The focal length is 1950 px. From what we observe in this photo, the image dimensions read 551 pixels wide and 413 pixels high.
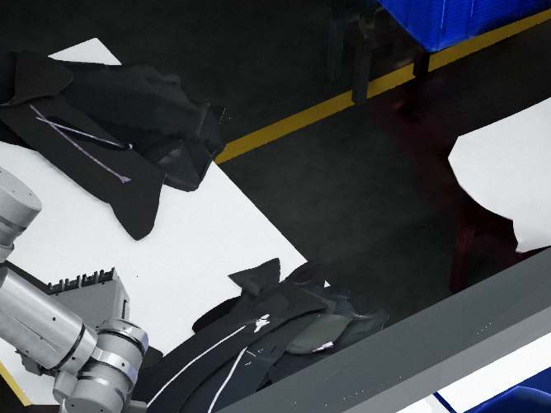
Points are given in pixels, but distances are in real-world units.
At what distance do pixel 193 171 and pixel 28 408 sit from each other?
61.6 cm

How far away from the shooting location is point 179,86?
3.656m

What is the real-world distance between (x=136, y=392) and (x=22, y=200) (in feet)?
2.171

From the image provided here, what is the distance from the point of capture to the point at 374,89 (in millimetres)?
4838

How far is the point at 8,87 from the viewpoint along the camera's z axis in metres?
3.636

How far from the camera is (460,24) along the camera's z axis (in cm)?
422.9

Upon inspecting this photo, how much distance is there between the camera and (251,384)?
305.6 centimetres

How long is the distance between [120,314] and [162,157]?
1.861 feet

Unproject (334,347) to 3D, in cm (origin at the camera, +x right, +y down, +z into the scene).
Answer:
(9.5, 22.7, 314.5)

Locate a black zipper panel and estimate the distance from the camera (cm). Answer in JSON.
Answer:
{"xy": [36, 82], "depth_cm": 361.5}

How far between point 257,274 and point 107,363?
2.522 ft

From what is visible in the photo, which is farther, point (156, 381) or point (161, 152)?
point (161, 152)

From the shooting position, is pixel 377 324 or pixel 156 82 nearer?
pixel 377 324

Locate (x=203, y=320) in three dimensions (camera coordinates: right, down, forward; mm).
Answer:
(-121, 190, 3263)

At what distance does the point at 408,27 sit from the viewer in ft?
14.018

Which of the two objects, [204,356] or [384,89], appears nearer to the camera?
[204,356]

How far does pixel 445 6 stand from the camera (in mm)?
4165

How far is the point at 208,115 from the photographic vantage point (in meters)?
3.621
